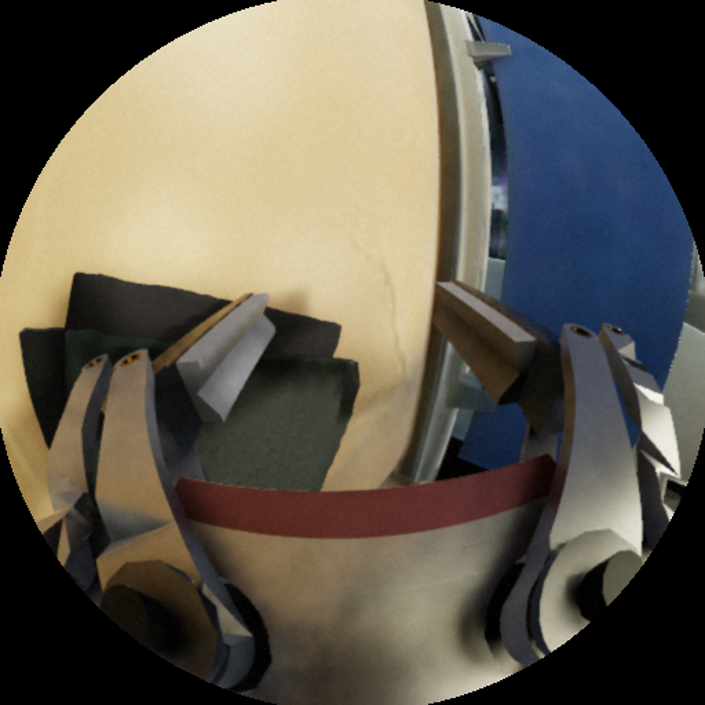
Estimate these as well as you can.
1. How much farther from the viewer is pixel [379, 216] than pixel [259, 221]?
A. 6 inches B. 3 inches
B
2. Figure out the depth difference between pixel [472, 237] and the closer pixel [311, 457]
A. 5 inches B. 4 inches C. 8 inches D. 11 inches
A
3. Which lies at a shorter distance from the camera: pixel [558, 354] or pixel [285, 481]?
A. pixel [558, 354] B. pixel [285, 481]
A
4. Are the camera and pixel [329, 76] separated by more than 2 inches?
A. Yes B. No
A
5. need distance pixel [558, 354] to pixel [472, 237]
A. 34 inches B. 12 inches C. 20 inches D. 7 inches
B
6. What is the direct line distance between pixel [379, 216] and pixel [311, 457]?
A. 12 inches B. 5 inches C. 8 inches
C
